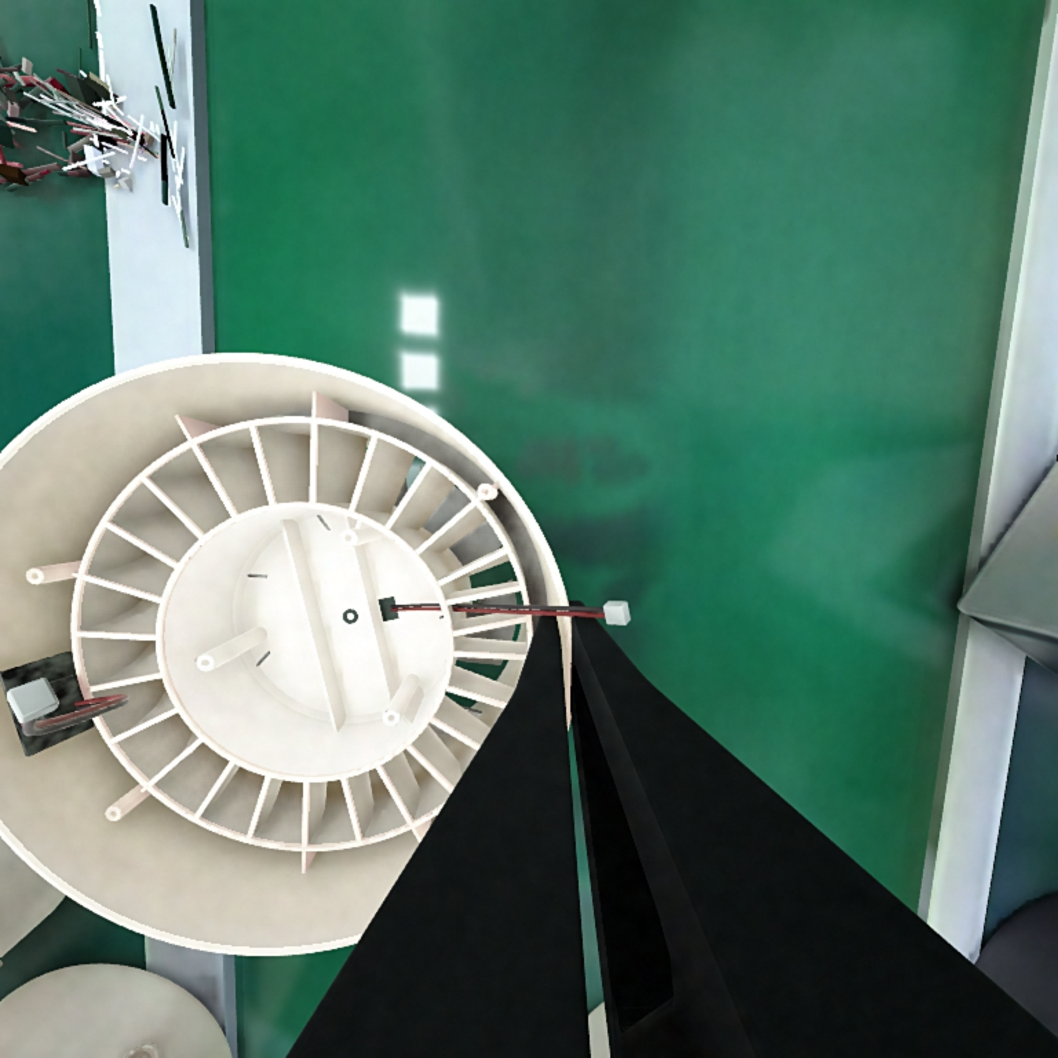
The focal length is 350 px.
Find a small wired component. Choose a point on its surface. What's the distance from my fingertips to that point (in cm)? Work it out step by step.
Where the fingertips would meet: pixel (561, 625), depth: about 9.0 cm
Small wired component: pixel (50, 714), depth: about 8.7 cm
Forward = object depth - fingertip depth = 8.7 - 9.0 = -0.3 cm
Right of the fingertips: about -12.8 cm
Down from the fingertips: about 2.2 cm
Straight-line distance = sqrt(forward^2 + right^2 + down^2) = sqrt((-0.3)^2 + (-12.8)^2 + 2.2^2) = 13.0 cm
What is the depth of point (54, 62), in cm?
15.5
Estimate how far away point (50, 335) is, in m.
0.163
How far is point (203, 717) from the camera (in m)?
0.098
